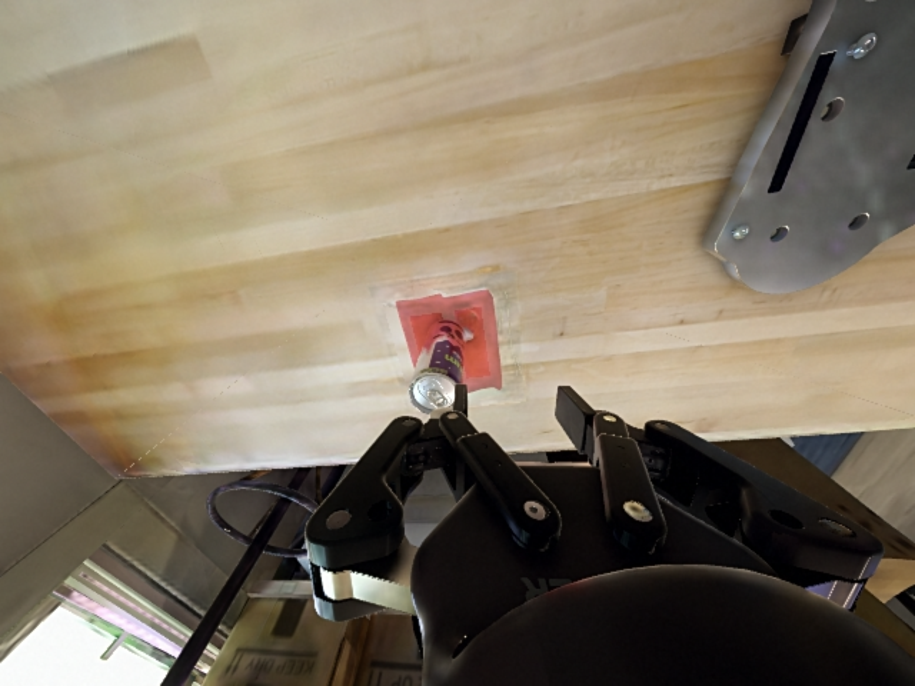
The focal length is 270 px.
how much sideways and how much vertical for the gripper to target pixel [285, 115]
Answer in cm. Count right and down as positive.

[-21.4, -23.4]

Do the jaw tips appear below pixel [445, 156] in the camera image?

yes

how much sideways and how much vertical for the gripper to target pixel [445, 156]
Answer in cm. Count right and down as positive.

[-4.9, -19.6]

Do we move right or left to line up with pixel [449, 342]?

left

